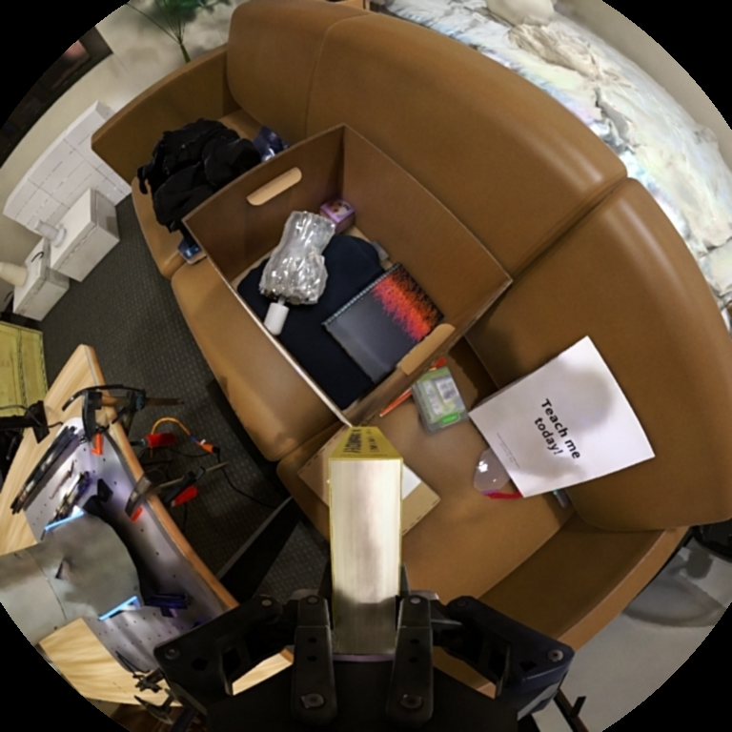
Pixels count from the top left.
From the camera, the white box located at [79, 251] is more distant than the folding umbrella located at [293, 267] by 495 mm.
Of the white sign located at [540, 452] and the point at [73, 239], the more distant from the viewpoint is the point at [73, 239].
From where the picture was taken, the yellow book located at [361, 583] is about 106 mm away.
The estimated depth of the spiral notebook located at [371, 338] from the camera is 574 mm.
The point at [468, 605] has a depth from the camera of 88 mm.
Measured from the camera, the point at [260, 478] sits behind the point at [374, 356] by 457 mm.
Of the point at [235, 640] and the point at [173, 365], the more remote from the camera is the point at [173, 365].
The depth of the point at [172, 335] is 1102 mm.
